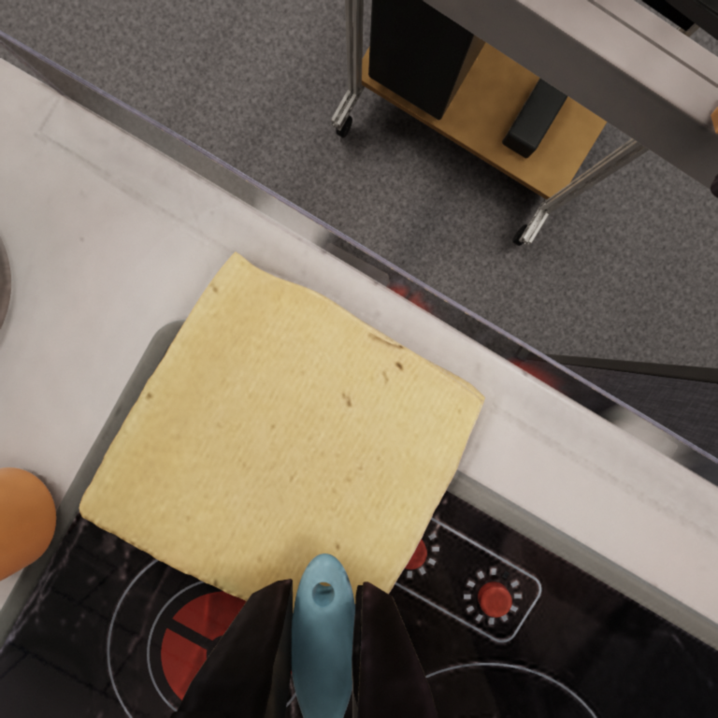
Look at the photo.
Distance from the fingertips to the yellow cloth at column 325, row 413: 5.9 cm.
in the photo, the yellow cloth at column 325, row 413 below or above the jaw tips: Above.
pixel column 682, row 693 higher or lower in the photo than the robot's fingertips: Lower.
